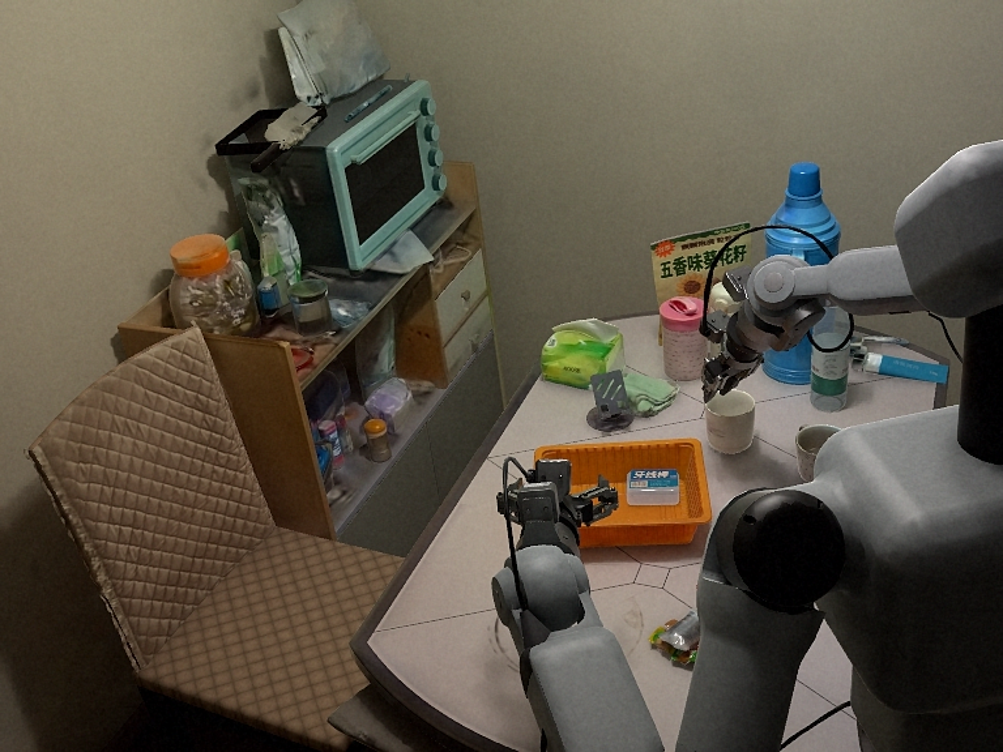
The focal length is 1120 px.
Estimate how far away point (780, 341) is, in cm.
151.9
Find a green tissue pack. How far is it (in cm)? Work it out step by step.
Position in the image: (573, 347)
Edges: (540, 354), (623, 354)
Apparent span = 623 - 540 = 83 px
Real span ≈ 15.3 cm
Depth = focal length * real span / apparent span = 1120 * 15.3 / 83 = 206.5 cm
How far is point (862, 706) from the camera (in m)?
1.17
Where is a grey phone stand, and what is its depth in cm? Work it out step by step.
Position in the image: (604, 419)
Edges: (601, 373), (613, 432)
Apparent span = sqrt((613 - 601)^2 + (432 - 373)^2) = 60 px
Real span ≈ 10.2 cm
Depth = focal length * real span / apparent span = 1120 * 10.2 / 60 = 190.4 cm
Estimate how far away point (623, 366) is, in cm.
206.1
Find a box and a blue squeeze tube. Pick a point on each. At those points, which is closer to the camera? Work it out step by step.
Box: pixel (665, 483), depth ≈ 172.1 cm
Blue squeeze tube: pixel (923, 372), depth ≈ 193.6 cm
Comparison: 172.1 < 193.6
Closer to the camera: box
